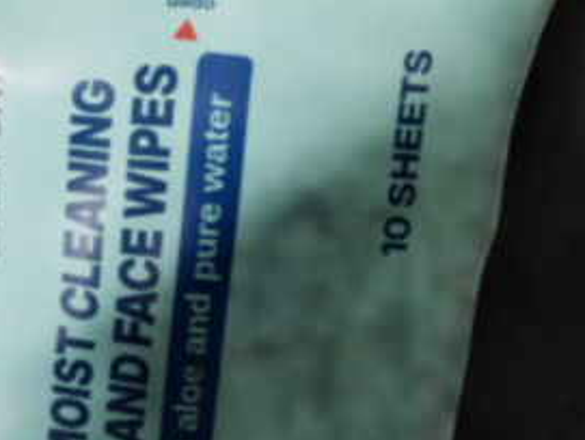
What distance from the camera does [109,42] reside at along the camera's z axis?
12.8cm

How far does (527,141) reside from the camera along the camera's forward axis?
0.524 ft

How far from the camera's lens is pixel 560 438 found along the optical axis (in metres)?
0.171

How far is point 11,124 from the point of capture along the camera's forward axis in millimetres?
130

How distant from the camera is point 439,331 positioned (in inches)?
5.38

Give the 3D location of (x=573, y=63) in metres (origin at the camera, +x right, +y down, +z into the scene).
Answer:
(0.028, -0.016, 0.157)

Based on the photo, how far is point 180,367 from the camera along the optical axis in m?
0.136

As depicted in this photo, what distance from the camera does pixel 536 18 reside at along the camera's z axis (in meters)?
0.134

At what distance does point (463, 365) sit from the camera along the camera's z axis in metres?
0.142

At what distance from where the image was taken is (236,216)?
0.132m
